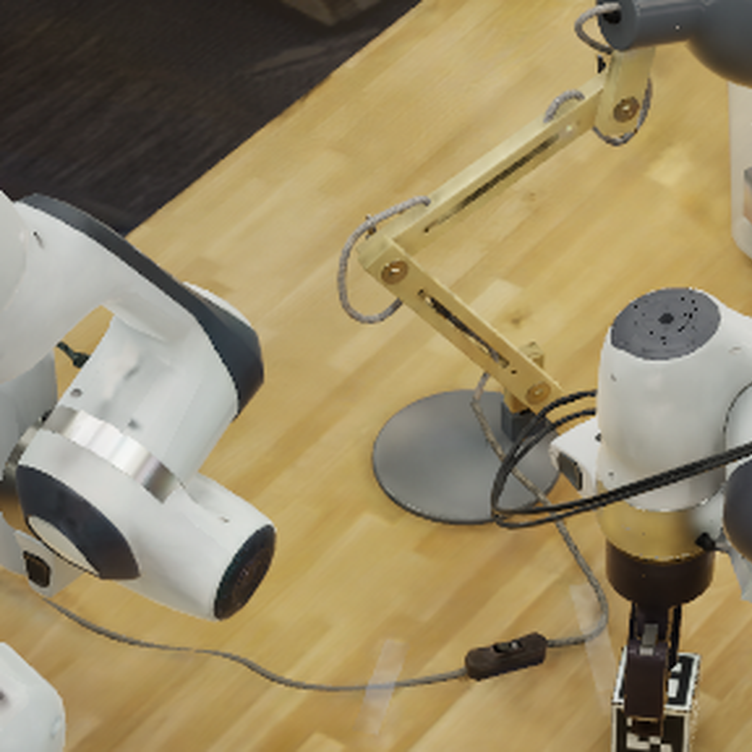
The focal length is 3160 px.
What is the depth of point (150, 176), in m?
3.900
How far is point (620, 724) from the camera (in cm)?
223.1
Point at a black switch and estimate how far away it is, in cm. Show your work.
Location: (486, 667)
Opposite edges: (465, 668), (548, 645)
Size in the image = sqrt((548 - 465)^2 + (668 - 645)^2) = 86 px
True size: about 6.3 cm
Distance = focal length * true size / size in the image = 3160 * 6.3 / 86 = 231.5 cm
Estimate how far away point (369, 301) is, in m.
2.618
